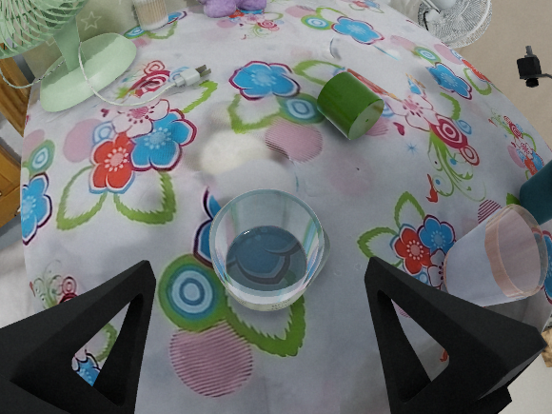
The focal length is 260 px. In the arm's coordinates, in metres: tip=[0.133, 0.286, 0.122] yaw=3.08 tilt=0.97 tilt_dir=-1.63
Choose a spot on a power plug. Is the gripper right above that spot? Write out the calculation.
Power plug: at (187, 78)
Going straight down, the gripper lands at: (261, 293)
Error right in the picture ≈ -0.083 m
Error up in the picture ≈ 0.231 m
Picture right, in the arm's axes = (cos(yaw), sin(yaw)) = (cos(3.08), sin(3.08)) = (-0.998, 0.062)
Picture up, in the arm's axes = (-sin(yaw), cos(yaw)) = (-0.062, -0.998)
Move = error right × picture right + error up × picture up = -0.083 × (-0.998, 0.062) + 0.231 × (-0.062, -0.998) = (0.069, -0.236) m
Goal = tip + move = (0.133, 0.286) + (0.069, -0.236) = (0.202, 0.050) m
Distance to move = √(0.069² + (-0.236)²) = 0.246 m
Lined up (within 0.02 m)? 0.246 ≥ 0.02, so no
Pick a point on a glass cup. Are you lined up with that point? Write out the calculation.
Glass cup: at (275, 233)
Going straight down, the gripper lands at: (261, 293)
Error right in the picture ≈ 0.011 m
Error up in the picture ≈ 0.045 m
Picture right, in the arm's axes = (cos(yaw), sin(yaw)) = (cos(3.08), sin(3.08)) = (-0.998, 0.062)
Picture up, in the arm's axes = (-sin(yaw), cos(yaw)) = (-0.062, -0.998)
Move = error right × picture right + error up × picture up = 0.011 × (-0.998, 0.062) + 0.045 × (-0.062, -0.998) = (-0.014, -0.044) m
Goal = tip + move = (0.133, 0.286) + (-0.014, -0.044) = (0.119, 0.242) m
Distance to move = √((-0.014)² + (-0.044)²) = 0.046 m
Lined up (within 0.02 m)? 0.046 ≥ 0.02, so no
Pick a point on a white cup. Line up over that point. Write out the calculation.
White cup: at (505, 259)
Going straight down, the gripper lands at: (261, 293)
Error right in the picture ≈ 0.215 m
Error up in the picture ≈ -0.004 m
Picture right, in the arm's axes = (cos(yaw), sin(yaw)) = (cos(3.08), sin(3.08)) = (-0.998, 0.062)
Picture up, in the arm's axes = (-sin(yaw), cos(yaw)) = (-0.062, -0.998)
Move = error right × picture right + error up × picture up = 0.215 × (-0.998, 0.062) + (-0.004) × (-0.062, -0.998) = (-0.214, 0.017) m
Goal = tip + move = (0.133, 0.286) + (-0.214, 0.017) = (-0.081, 0.303) m
Distance to move = √((-0.214)² + 0.017²) = 0.215 m
Already lined up (within 0.02 m)? 0.215 ≥ 0.02, so no
